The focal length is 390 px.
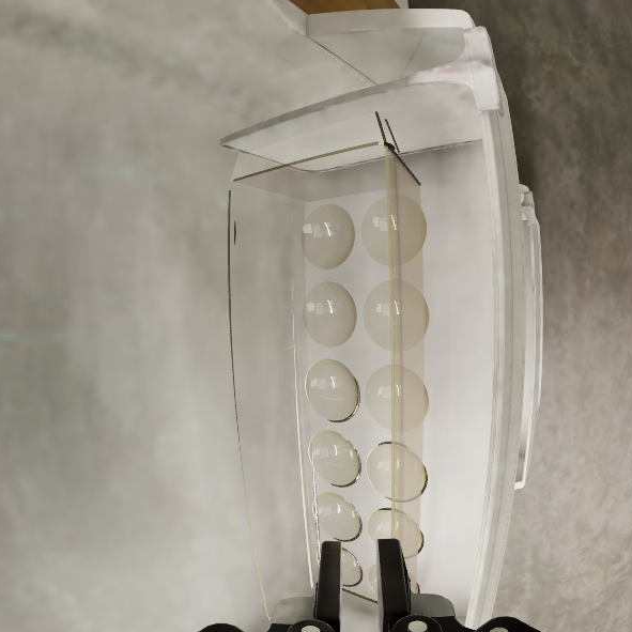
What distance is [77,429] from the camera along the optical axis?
16.5cm

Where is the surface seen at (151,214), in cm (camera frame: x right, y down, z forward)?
(-9.3, -5.5, 19.8)

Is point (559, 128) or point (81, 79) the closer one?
point (81, 79)

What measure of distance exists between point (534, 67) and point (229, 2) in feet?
3.70

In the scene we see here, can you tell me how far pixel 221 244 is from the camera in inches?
9.47

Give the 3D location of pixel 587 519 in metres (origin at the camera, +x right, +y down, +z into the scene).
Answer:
(0.790, 0.633, 0.846)

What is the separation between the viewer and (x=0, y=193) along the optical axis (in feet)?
0.42

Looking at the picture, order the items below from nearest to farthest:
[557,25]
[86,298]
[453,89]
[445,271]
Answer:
[453,89] < [86,298] < [445,271] < [557,25]

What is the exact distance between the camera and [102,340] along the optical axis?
7.01 inches

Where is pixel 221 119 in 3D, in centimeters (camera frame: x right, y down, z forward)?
(-6.6, -13.0, 23.2)

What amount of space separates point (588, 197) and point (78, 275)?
1.10 m

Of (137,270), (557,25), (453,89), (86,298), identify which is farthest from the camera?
(557,25)

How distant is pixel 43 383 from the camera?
15.2 centimetres

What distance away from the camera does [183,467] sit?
216 millimetres

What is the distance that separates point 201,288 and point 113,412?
9.0 centimetres

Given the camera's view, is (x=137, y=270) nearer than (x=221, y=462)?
Yes

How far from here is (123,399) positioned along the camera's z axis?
0.19 meters

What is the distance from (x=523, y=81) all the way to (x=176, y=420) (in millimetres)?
1202

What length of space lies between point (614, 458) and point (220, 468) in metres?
1.10

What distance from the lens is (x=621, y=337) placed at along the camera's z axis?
0.79 metres

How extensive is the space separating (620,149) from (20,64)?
1.18 m

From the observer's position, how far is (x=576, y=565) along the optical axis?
2.809 feet

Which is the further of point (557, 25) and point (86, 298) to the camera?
point (557, 25)
